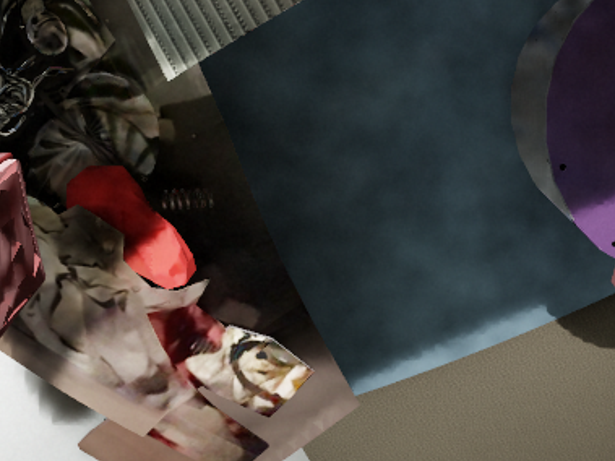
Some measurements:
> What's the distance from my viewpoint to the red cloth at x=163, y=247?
0.631 m.
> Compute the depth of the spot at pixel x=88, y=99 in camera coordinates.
0.717 m.
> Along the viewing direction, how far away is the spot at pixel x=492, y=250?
1.198 m.
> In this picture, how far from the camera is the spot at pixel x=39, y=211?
0.607 m.
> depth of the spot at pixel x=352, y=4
1.072 m.
